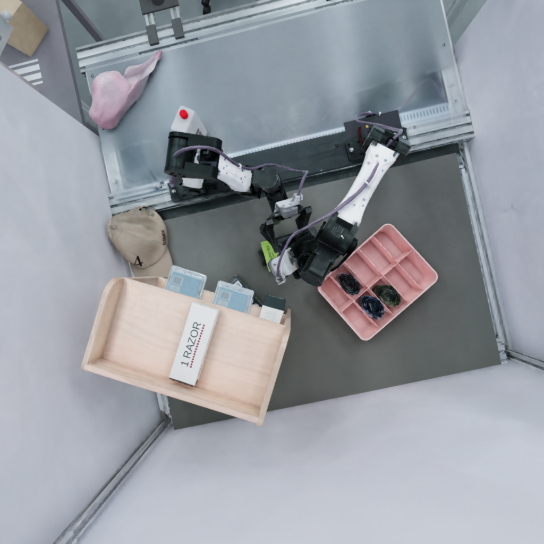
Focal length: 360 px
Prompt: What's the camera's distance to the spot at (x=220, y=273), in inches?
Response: 48.7 inches.

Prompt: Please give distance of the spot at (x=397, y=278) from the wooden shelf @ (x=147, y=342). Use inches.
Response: 31.7 inches.

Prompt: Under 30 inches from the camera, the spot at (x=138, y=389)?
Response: No.

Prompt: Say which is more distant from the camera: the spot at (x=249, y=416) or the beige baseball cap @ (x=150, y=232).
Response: The beige baseball cap @ (x=150, y=232).

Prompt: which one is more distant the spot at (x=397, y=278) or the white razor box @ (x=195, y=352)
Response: The spot at (x=397, y=278).

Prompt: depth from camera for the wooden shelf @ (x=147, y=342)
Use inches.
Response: 31.8 inches.

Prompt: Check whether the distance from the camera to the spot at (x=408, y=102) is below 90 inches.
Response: Yes.

